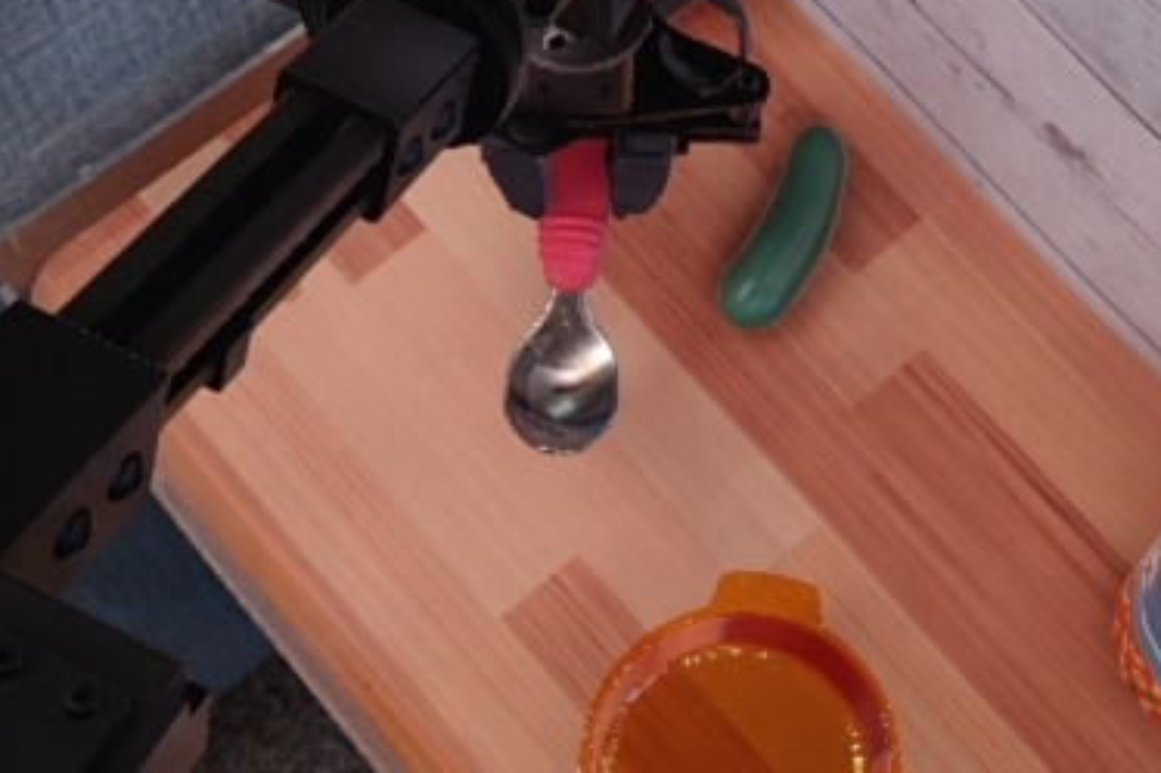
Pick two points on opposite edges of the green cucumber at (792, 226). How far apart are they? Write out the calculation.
Physical span ≈ 6.9 cm
Edge pixels: (739, 328), (840, 137)
Span in the image = √((840 - 739)² + (328 - 137)²) = 216 px
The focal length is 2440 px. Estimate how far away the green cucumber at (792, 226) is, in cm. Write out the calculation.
Depth = focal length · physical span / span in the image = 2440 · 6.9 / 216 = 77.9 cm
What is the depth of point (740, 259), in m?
0.728
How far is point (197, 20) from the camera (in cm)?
76.3
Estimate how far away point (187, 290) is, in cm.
39.9
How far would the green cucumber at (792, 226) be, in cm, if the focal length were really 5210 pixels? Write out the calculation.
Depth = focal length · physical span / span in the image = 5210 · 6.9 / 216 = 166.4 cm
